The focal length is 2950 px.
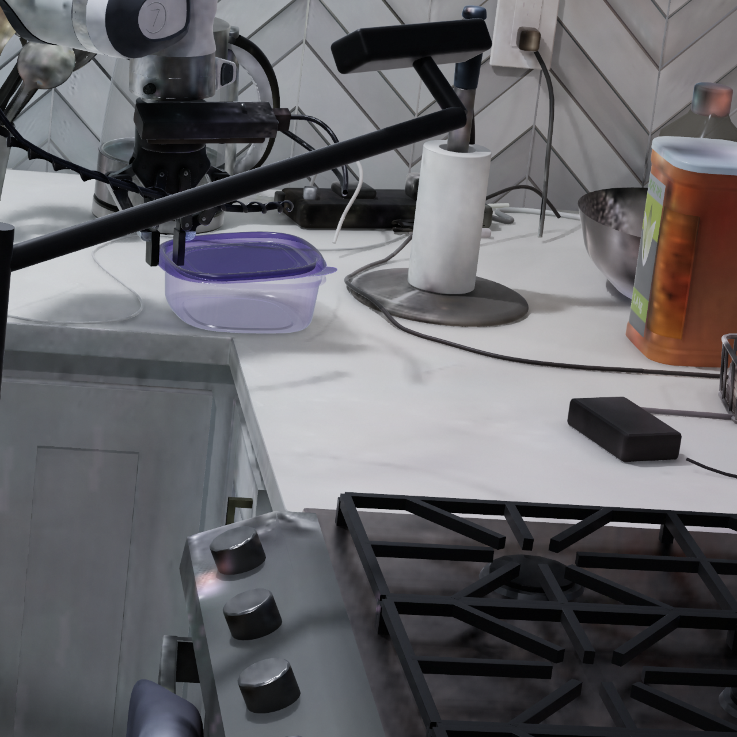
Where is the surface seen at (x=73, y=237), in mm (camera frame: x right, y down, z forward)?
(-231, -103, 2318)

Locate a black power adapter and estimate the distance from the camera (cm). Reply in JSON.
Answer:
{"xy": [638, 436], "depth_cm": 280.5}

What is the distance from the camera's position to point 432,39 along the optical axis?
257.0cm

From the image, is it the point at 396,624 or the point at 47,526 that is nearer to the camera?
the point at 396,624

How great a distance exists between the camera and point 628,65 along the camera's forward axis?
3.677 m

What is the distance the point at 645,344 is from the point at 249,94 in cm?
71.8

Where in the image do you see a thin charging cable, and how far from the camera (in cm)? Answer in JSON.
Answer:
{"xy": [26, 319], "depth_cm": 302.7}

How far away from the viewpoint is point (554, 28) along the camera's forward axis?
3644mm

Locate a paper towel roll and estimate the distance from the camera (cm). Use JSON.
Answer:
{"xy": [445, 212], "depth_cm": 320.8}

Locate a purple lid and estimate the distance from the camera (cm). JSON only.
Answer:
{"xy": [286, 252], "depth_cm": 314.8}

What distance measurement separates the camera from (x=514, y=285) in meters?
3.369

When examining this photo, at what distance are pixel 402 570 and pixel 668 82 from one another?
1383 mm

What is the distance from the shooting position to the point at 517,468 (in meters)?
2.757

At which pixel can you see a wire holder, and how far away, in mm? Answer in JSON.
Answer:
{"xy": [722, 390], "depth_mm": 3052}

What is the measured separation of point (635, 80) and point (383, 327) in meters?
0.696

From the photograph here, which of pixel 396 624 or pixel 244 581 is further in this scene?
pixel 244 581

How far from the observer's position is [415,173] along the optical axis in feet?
11.754

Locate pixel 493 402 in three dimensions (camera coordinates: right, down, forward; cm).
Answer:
(12.5, 3.4, 294.5)

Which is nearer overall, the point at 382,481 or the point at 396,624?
the point at 396,624

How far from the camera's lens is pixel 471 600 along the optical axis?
233.8cm

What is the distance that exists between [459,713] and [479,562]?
319mm

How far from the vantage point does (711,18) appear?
367.4cm
